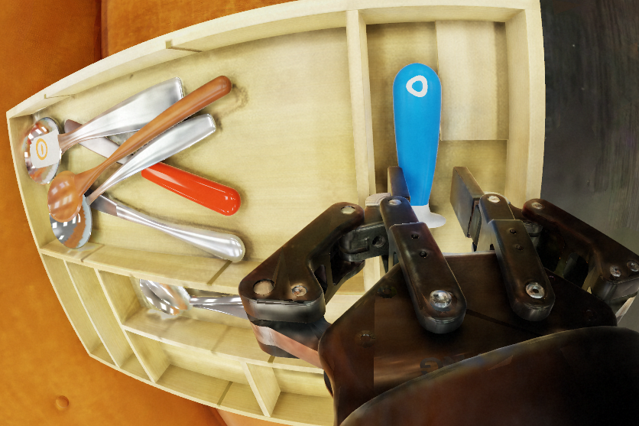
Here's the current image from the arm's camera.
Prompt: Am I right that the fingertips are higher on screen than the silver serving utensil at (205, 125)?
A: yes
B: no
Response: B

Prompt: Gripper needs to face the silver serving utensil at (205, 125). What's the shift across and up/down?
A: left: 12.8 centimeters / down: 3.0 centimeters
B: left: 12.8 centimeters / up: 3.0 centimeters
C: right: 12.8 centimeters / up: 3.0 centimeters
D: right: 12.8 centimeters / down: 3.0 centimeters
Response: B

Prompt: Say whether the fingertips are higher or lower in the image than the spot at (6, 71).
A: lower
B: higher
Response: A

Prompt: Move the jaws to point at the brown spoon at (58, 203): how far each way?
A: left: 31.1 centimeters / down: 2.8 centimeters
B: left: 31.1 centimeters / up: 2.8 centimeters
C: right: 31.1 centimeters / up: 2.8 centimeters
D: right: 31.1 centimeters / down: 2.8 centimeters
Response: A

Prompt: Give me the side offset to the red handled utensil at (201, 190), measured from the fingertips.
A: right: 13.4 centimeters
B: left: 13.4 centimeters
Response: B

